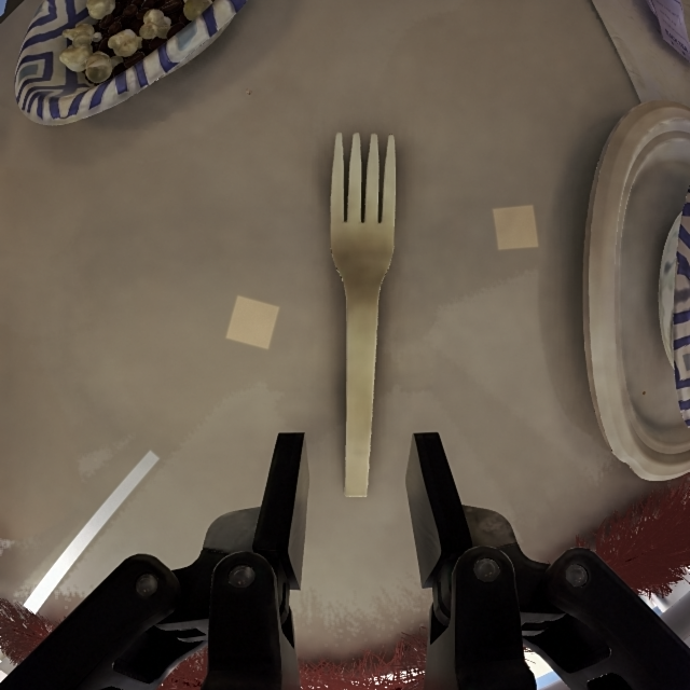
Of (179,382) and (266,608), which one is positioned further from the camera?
(179,382)

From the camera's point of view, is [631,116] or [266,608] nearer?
[266,608]

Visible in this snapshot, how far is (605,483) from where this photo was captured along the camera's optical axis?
0.150 m

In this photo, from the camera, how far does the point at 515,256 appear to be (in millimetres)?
127

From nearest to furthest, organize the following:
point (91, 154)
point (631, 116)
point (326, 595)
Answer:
point (631, 116) → point (91, 154) → point (326, 595)

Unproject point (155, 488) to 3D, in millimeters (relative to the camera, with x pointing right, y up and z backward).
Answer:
(-99, -75, -149)

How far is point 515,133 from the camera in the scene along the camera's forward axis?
0.116 metres

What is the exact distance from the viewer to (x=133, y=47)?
90 millimetres

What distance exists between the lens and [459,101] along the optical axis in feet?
0.372

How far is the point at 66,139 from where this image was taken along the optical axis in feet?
0.369

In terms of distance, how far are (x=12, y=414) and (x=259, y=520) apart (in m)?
0.213

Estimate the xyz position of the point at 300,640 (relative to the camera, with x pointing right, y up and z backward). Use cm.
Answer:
(-3.1, -20.8, -17.5)

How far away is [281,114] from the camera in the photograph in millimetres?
115

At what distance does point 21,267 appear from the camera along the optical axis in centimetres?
12.5

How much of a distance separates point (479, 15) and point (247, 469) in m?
0.249

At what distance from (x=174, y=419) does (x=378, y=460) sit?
0.095m

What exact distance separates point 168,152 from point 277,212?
0.196ft
